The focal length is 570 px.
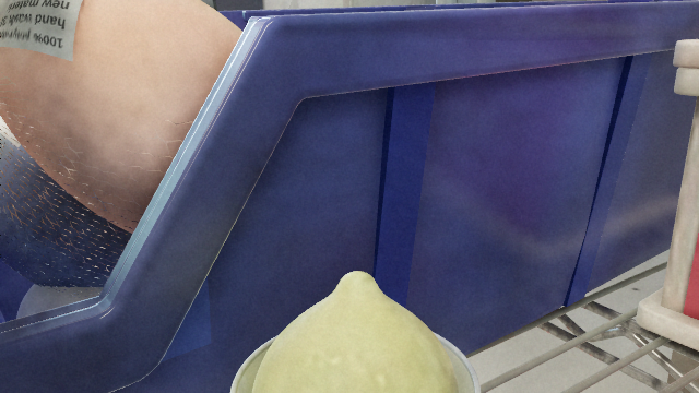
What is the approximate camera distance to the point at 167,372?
0.473 feet

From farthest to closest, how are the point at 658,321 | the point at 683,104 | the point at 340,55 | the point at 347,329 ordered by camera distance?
1. the point at 683,104
2. the point at 658,321
3. the point at 340,55
4. the point at 347,329

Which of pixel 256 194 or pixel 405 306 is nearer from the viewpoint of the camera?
pixel 256 194

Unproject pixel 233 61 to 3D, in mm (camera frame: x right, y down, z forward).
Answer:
(-25, -29, 125)

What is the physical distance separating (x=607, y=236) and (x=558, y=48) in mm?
118

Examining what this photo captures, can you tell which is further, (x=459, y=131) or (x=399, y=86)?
(x=459, y=131)

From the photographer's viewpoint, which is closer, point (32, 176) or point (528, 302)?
point (32, 176)

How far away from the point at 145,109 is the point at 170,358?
2.46 inches

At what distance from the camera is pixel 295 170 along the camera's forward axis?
5.71 inches

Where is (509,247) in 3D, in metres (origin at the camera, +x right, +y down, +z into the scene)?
(0.060, 0.019, 0.215)

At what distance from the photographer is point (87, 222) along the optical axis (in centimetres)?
17.3

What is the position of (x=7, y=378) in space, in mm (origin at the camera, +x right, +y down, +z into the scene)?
(-65, 34, 108)

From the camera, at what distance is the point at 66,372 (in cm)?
11.4

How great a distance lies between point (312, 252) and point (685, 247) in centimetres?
16.6

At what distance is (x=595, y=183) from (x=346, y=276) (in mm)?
162

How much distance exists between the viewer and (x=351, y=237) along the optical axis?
0.541 ft

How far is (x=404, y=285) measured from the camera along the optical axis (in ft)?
0.609

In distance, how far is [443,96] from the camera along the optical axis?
0.167m

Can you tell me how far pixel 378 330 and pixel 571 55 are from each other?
125 mm

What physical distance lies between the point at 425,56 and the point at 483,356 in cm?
142.7

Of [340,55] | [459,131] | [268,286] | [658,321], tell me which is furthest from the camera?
[658,321]

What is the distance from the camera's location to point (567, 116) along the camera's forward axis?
0.683 feet

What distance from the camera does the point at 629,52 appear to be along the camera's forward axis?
0.206 meters
